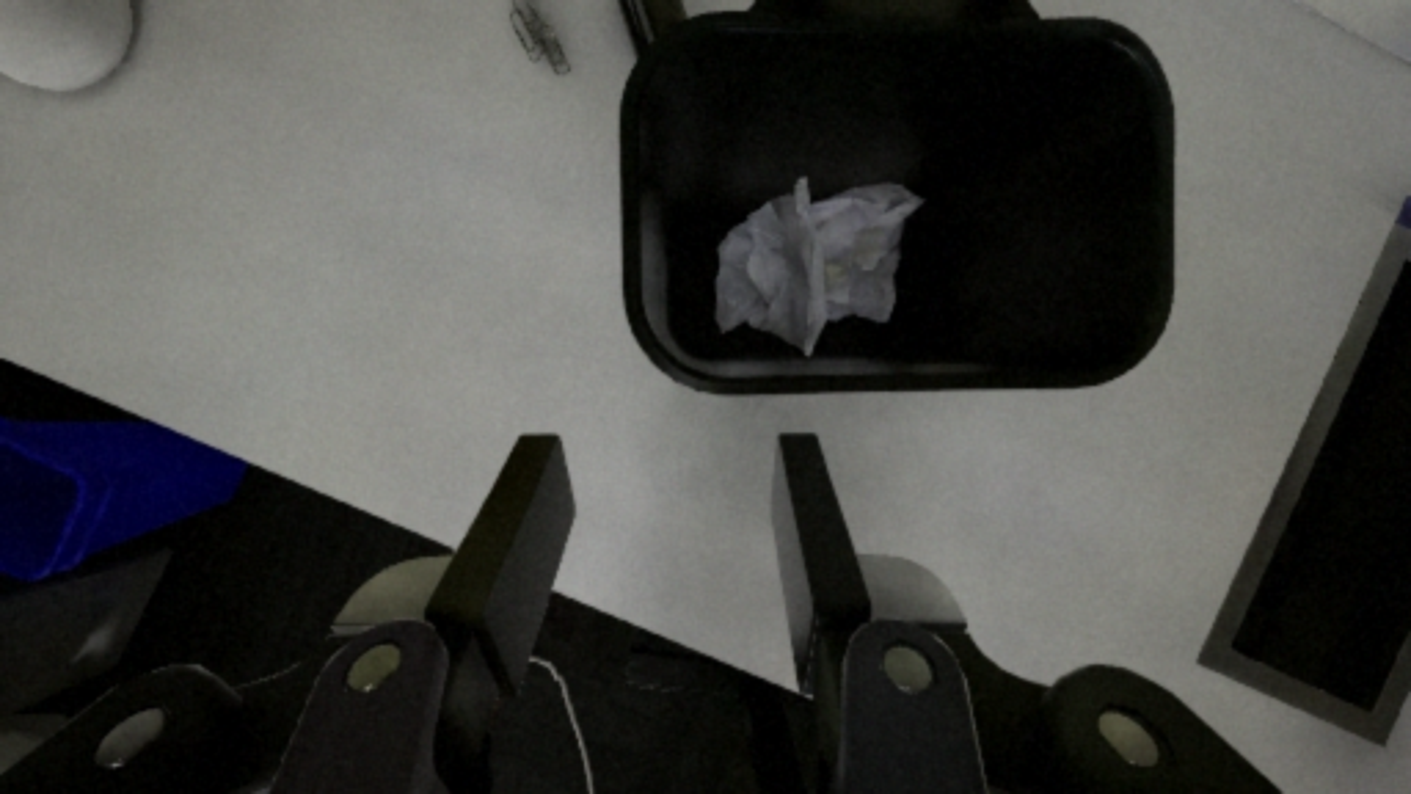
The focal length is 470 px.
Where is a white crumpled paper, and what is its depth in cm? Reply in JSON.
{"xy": [778, 301], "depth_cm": 27.2}
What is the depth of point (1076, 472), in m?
0.34
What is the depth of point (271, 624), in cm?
114.5
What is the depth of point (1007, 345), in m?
0.23
